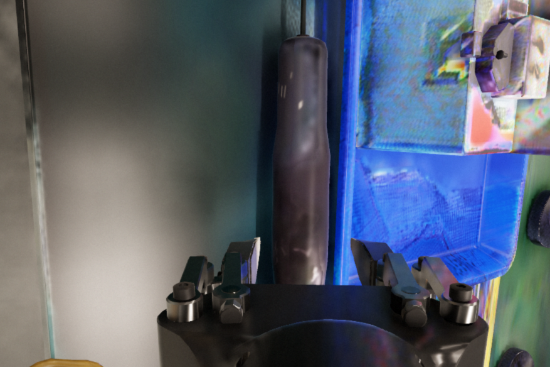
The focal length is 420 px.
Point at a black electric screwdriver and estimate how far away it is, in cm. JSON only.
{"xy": [298, 87], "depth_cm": 24.7}
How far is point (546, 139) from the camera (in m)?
0.26
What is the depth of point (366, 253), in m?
0.19
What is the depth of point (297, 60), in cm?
24.4
